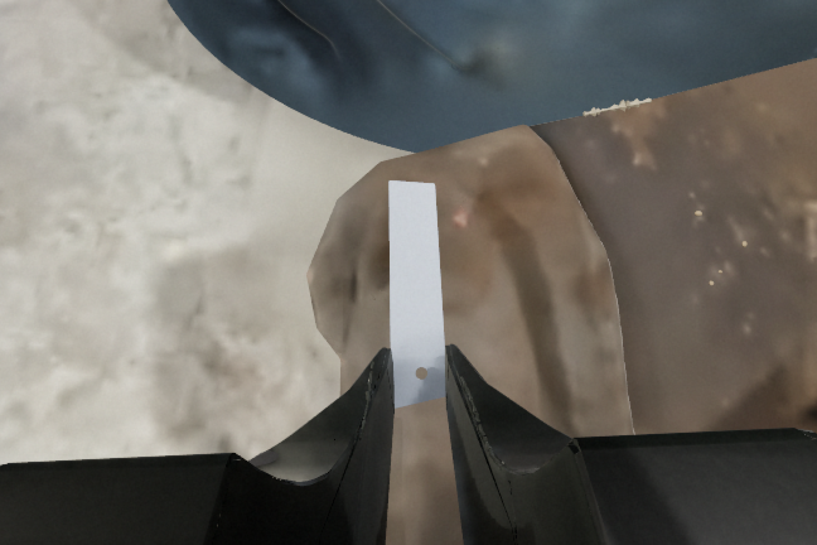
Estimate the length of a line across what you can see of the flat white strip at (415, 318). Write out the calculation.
True size ≈ 7.0 cm
Edge pixels: (409, 181), (420, 402)
Size in pixels = sqrt((420 - 409)^2 + (402 - 181)^2) = 221 px
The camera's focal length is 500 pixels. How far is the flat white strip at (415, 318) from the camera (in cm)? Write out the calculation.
Depth = focal length * true size / size in pixels = 500 * 7.0 / 221 = 15.8 cm
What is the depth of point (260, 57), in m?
0.640
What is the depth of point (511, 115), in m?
0.596
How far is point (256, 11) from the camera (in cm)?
61.8
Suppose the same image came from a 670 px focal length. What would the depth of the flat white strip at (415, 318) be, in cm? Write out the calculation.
Depth = focal length * true size / size in pixels = 670 * 7.0 / 221 = 21.2 cm
